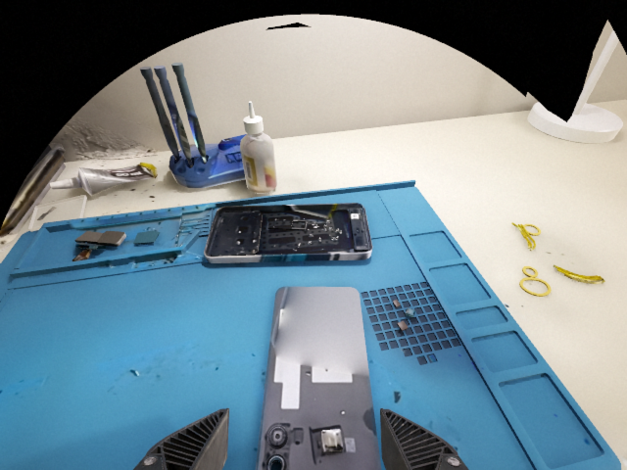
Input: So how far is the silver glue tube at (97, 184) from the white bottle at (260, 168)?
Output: around 0.194 m
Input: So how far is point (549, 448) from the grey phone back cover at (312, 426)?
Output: around 0.145 m
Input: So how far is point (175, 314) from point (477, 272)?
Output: around 0.267 m
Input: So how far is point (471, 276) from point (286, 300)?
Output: around 0.171 m
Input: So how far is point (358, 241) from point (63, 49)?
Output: around 0.287 m
